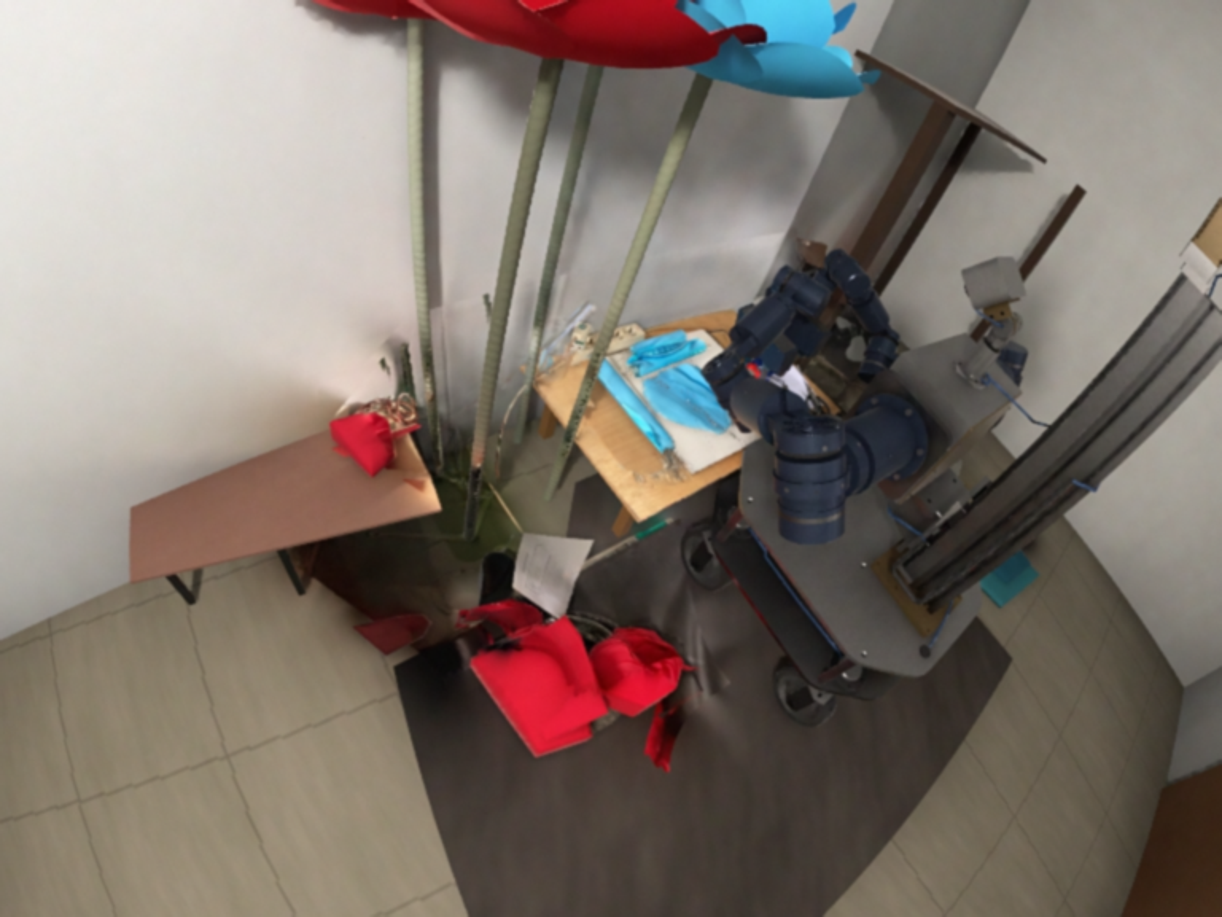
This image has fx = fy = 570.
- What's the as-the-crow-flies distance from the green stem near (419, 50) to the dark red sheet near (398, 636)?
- Around 41.8 in
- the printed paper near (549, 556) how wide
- Around 5.9 in
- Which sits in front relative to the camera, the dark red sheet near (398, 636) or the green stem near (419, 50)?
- The green stem
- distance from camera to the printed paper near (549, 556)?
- Around 52.4 in
